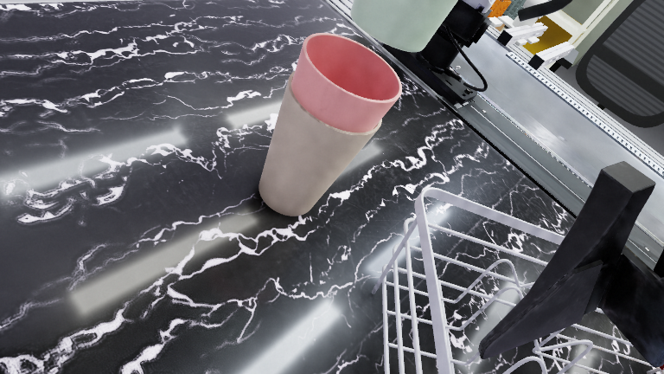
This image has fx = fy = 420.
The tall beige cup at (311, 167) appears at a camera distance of 366 mm.
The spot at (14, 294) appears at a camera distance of 281 mm.
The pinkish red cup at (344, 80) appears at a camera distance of 390 mm.
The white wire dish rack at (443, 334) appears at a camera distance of 256 mm.
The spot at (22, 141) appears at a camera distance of 358 mm.
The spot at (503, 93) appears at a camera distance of 907 mm.
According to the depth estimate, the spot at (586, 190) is 750 mm from the camera.
